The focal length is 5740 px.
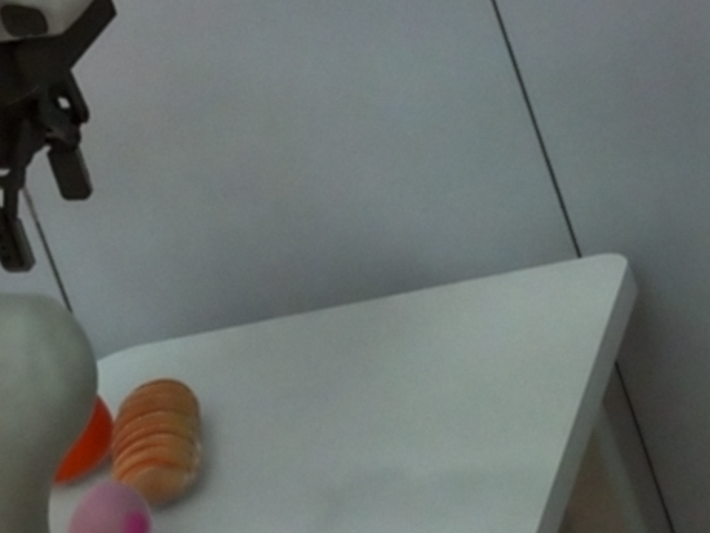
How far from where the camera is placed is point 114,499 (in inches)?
154.35

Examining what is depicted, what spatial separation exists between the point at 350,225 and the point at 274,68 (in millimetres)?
134

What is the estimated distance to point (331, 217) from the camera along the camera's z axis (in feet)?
13.75

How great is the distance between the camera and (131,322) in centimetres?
427.0

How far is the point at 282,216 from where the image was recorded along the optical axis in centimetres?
419.9

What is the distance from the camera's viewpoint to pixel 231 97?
13.655 ft

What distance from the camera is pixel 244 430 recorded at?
4087 mm

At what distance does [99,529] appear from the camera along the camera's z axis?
3.91 meters

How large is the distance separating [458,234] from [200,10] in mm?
250

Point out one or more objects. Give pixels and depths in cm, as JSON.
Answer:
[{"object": "pink peach", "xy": [102, 518], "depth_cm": 391.5}, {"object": "orange ridged bread", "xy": [154, 415], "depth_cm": 405.9}]

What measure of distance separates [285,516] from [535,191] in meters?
0.35

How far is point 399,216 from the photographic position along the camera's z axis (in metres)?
4.18

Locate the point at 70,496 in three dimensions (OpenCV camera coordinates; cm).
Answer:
(-20.3, 16.4, 408.2)

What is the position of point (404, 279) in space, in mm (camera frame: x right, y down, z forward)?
(36, 10, 4203)
